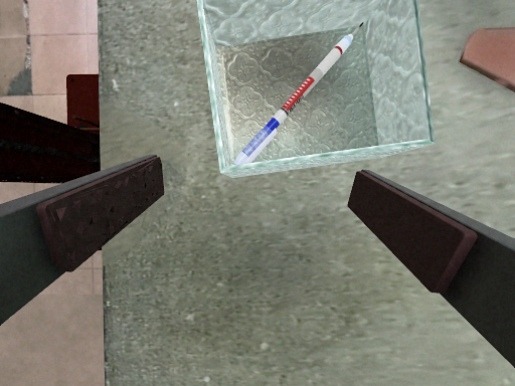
Q1. If the gripper were to line up with the surface at [270, 131], would it shift left or right?
A1. right

Q2. Quick one: lateral offset from the jaws to the surface at [487, 30]? Measure in cm. A rough figure will do.
A2. right by 21 centimetres

Q3. How far in front of the tool tip does the surface at [270, 131] sit along the gripper's pointing direction, ignoring sideways offset? Measure in cm. A rough figure will do.
A3. 10 centimetres

